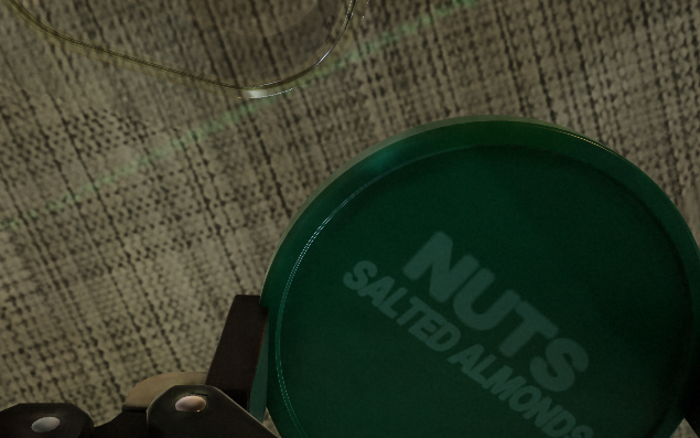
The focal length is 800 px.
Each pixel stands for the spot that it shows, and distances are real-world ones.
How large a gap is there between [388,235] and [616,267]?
0.142ft

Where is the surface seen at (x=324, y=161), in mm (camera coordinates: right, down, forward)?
(-7, -16, 227)

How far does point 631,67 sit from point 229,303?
0.135 meters

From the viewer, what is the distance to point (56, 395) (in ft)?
0.830

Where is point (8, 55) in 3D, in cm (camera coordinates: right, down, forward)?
(-9.3, -4.4, 21.6)

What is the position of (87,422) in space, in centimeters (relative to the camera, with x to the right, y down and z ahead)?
(-3.5, 2.7, 10.6)

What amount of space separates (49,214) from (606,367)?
0.161m

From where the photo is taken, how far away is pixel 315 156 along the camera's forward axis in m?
0.227

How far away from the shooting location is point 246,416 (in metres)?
0.108

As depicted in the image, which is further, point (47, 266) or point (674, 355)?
point (47, 266)

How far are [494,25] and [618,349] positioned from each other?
0.099m

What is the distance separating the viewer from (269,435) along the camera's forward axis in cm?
10.4

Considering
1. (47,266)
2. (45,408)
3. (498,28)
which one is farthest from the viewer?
(47,266)

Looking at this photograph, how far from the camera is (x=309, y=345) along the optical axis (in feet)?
0.497

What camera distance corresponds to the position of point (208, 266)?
23.8cm

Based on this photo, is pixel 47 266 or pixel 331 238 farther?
pixel 47 266

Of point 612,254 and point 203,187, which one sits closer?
point 612,254

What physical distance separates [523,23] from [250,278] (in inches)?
4.22

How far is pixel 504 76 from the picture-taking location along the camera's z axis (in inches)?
8.64

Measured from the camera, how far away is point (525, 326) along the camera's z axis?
5.96 inches

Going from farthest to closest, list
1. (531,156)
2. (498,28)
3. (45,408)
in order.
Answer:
(498,28) > (531,156) > (45,408)

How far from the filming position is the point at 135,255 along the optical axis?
237mm

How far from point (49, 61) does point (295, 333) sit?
11.7cm
